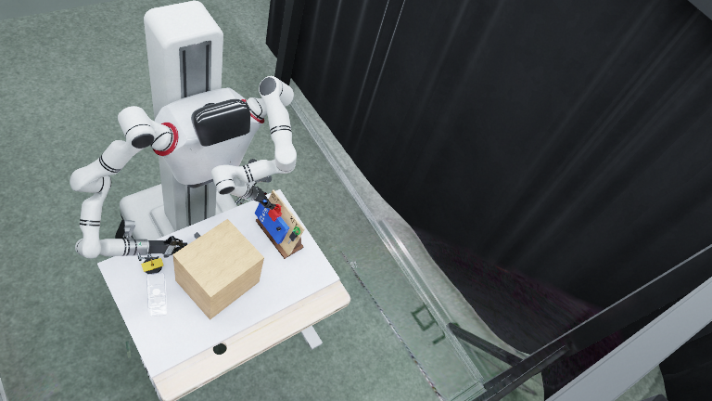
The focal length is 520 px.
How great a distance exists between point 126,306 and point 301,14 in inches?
77.92

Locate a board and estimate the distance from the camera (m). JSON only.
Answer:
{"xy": [292, 249], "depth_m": 2.144}

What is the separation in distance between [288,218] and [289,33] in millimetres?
1539

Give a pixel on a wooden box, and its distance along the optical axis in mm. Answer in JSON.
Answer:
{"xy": [198, 267], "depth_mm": 1835}

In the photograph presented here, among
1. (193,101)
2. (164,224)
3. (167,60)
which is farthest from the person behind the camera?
(164,224)

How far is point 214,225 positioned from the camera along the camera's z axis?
218.4 centimetres

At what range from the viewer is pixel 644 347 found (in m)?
0.672

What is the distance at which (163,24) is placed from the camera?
1.541 metres

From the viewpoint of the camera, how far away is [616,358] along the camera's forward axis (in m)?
0.653

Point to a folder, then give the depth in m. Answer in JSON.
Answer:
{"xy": [279, 226], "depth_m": 2.111}

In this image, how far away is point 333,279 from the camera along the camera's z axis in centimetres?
217.7

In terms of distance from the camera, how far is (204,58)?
163.6cm

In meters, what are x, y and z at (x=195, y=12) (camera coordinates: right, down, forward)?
(-0.492, -0.575, 1.602)

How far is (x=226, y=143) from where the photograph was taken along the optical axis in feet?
5.692

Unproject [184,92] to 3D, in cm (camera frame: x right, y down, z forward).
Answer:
(-55.7, -35.2, 170.5)

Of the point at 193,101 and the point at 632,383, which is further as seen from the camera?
the point at 193,101

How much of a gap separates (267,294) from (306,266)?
204 millimetres

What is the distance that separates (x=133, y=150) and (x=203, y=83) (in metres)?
0.325

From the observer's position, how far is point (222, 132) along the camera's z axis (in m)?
1.617

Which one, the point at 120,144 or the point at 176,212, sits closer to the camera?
the point at 120,144
